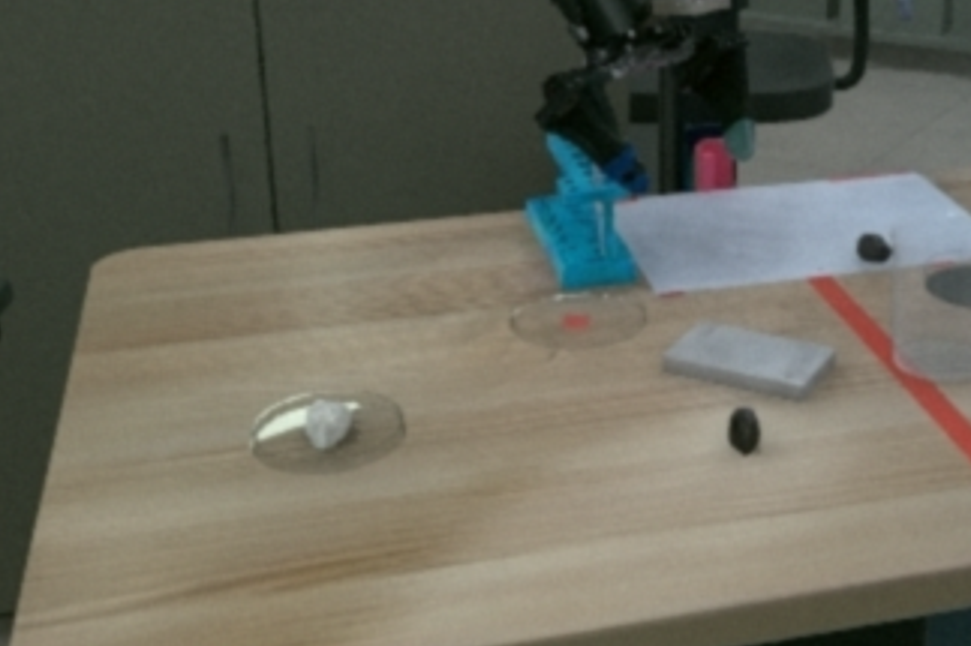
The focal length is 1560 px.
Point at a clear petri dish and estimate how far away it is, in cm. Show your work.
Position in the image: (599, 323)
Opposite edges: (511, 315), (646, 315)
Span in the image = 646 - 511 = 135 px
Physical span ≈ 9.7 cm
Depth = focal length · physical span / span in the image = 1560 · 9.7 / 135 = 112.1 cm
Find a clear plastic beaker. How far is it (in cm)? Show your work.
Position in the image: (936, 301)
Opposite edges: (946, 213), (946, 380)
Span in the image = 380 - 213 = 167 px
Physical span ≈ 11.5 cm
Depth = focal length · physical span / span in the image = 1560 · 11.5 / 167 = 107.4 cm
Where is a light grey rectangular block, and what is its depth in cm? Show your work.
Position in the image: (732, 350)
Opposite edges: (673, 345), (826, 376)
Span in the image = √((826 - 673)² + (376 - 345)²) = 156 px
Physical span ≈ 10.4 cm
Depth = focal length · physical span / span in the image = 1560 · 10.4 / 156 = 104.0 cm
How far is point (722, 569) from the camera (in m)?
0.819
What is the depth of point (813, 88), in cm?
269.5
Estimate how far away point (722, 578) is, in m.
0.811
